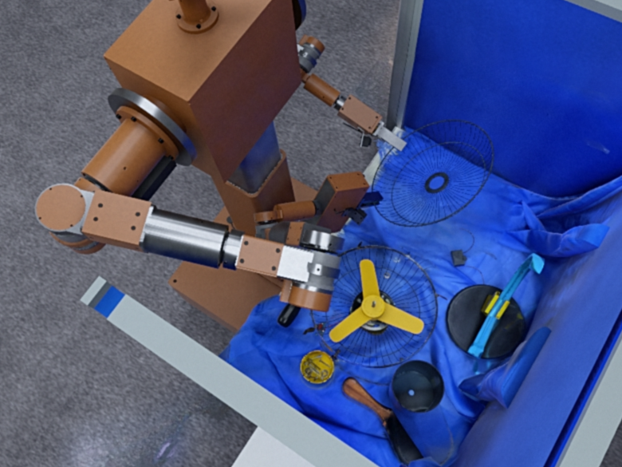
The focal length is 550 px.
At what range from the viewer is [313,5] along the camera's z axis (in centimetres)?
265.1

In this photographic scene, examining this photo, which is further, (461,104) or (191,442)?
(191,442)

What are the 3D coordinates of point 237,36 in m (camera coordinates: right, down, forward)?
(-0.114, -0.302, 0.862)

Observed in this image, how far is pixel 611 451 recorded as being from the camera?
1832 millimetres

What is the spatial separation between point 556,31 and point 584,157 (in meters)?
0.323

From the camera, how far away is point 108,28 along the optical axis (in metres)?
2.684

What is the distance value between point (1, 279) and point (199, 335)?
86.8cm

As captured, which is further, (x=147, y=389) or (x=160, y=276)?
(x=160, y=276)

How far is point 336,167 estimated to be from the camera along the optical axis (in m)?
2.312

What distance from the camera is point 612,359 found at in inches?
26.95

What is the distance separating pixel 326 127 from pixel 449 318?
1.309 metres

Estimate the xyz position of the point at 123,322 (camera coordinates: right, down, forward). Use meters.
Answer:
(-0.254, 0.120, 0.737)

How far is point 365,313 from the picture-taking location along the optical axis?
1.221 metres

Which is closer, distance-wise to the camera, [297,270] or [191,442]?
[297,270]

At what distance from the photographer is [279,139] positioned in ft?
7.814

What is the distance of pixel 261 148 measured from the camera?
117.6 cm

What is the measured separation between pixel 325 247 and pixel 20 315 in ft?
5.951
